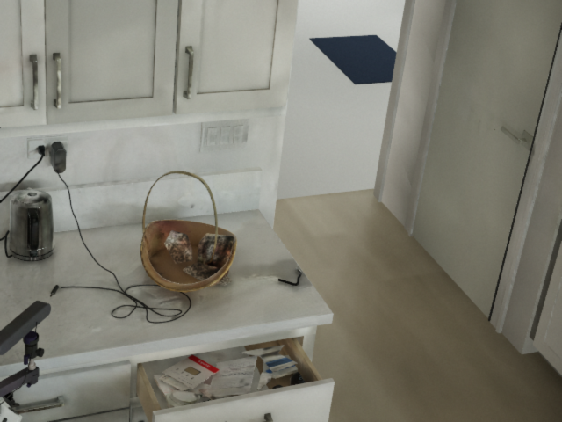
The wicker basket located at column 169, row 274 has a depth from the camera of 10.3 feet.
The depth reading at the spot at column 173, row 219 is 11.3 feet.
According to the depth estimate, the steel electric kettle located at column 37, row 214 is 10.0 feet from the camera.
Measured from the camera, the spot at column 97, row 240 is 10.8 feet away.
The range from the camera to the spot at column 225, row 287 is 10.3 feet.
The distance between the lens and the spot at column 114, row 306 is 9.8 feet.
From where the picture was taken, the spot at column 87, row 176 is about 10.7 feet away.
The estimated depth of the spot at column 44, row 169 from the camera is 10.5 feet.
